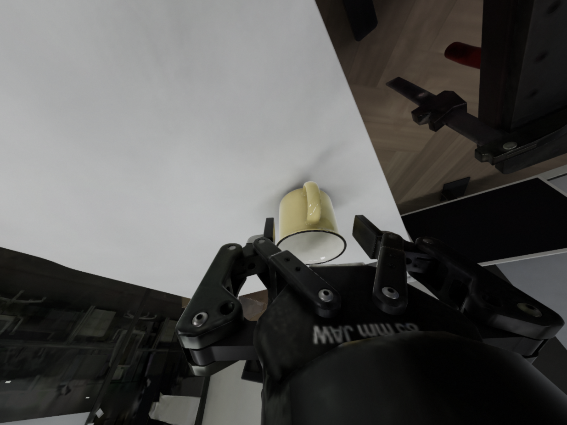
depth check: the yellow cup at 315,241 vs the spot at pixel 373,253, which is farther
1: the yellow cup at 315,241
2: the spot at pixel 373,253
1
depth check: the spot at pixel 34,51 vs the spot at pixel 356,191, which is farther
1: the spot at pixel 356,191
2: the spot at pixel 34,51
1
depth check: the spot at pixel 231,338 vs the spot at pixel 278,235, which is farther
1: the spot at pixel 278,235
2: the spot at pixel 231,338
1
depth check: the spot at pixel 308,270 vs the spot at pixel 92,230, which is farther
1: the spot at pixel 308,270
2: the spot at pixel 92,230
2
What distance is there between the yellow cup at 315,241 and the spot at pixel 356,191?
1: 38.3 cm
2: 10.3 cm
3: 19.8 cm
2
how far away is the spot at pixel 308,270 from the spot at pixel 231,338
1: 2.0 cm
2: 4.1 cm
2
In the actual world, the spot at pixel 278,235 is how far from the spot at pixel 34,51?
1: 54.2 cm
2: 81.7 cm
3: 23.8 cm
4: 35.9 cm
4
